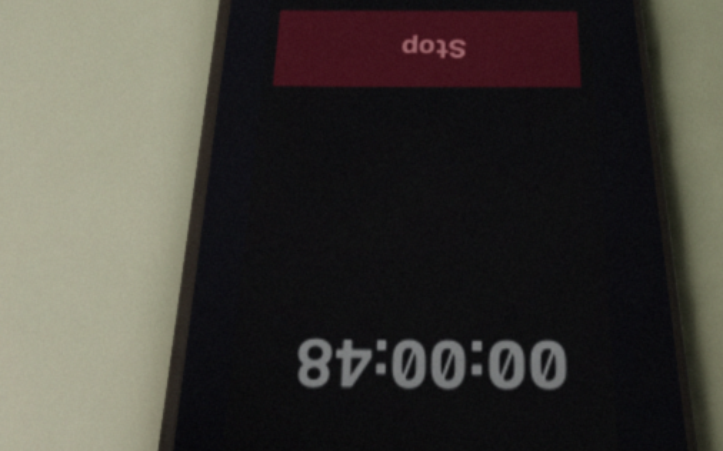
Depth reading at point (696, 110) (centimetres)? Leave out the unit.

15.2

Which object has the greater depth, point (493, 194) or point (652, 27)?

point (652, 27)

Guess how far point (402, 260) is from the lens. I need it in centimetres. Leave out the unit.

13.2

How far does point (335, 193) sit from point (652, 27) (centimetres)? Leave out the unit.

7.8

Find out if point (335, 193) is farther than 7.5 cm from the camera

Yes.

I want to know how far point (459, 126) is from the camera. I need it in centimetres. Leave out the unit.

14.1

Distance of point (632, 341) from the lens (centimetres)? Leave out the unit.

12.6

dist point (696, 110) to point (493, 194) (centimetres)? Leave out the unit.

5.0

